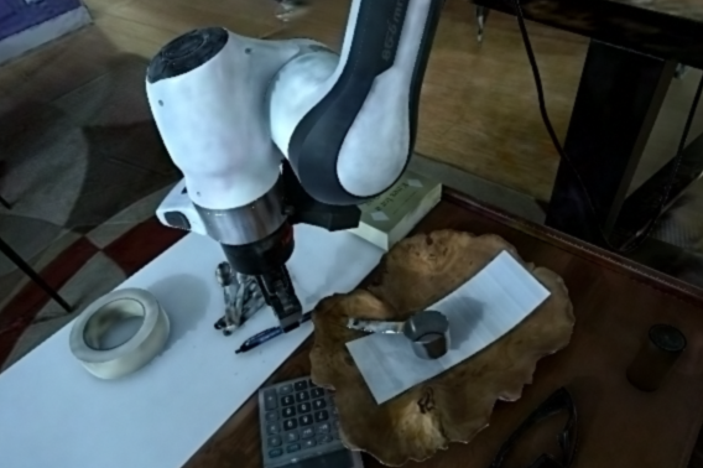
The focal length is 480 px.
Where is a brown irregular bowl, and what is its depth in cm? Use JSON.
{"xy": [392, 294], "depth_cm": 59.9}
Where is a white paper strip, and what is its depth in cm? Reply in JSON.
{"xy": [477, 329], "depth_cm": 57.4}
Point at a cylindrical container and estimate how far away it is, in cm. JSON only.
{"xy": [662, 337], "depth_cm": 46.7}
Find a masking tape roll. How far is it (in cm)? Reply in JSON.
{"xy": [133, 305], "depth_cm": 65.3}
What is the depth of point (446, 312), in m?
0.595
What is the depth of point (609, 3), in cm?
60.1
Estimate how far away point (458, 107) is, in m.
1.699
